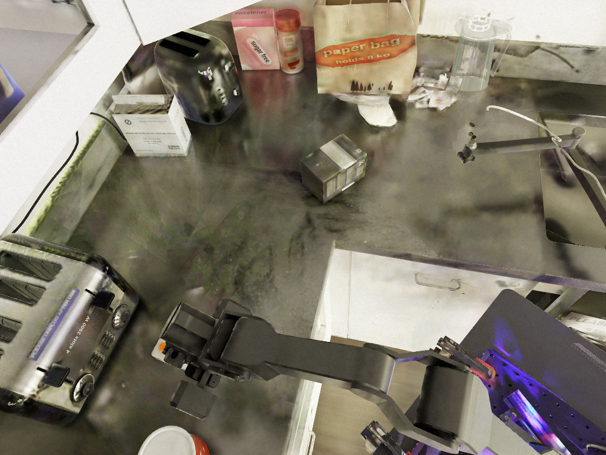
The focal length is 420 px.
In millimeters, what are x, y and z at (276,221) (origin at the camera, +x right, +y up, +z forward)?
(-63, 15, 998)

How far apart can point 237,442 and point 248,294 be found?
0.922ft

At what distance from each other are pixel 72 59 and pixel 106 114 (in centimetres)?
63.2

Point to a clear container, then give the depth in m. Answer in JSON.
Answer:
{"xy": [468, 63], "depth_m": 1.101}

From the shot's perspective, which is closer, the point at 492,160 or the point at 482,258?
the point at 482,258

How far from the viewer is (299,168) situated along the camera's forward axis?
3.546 ft

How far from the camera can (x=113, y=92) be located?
111.5 cm

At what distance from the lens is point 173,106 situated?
1056 millimetres

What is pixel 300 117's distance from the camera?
118.2cm

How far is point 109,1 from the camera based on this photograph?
55.3 centimetres

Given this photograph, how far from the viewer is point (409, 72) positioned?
3.535ft

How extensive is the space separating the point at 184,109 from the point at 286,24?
0.361 m

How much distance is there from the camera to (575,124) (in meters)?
1.139

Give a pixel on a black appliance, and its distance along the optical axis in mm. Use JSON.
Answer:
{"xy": [193, 61], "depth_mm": 1045}

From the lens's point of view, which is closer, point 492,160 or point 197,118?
point 492,160

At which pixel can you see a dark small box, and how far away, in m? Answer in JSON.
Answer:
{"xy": [341, 153], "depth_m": 0.981}

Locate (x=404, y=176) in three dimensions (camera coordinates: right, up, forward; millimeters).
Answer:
(249, 124, 1041)

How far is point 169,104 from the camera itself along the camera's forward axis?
3.423 ft

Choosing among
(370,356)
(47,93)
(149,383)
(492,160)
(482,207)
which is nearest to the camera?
(370,356)

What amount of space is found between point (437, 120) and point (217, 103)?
58.8 centimetres

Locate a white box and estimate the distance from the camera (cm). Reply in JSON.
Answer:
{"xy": [159, 117], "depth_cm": 103.4}
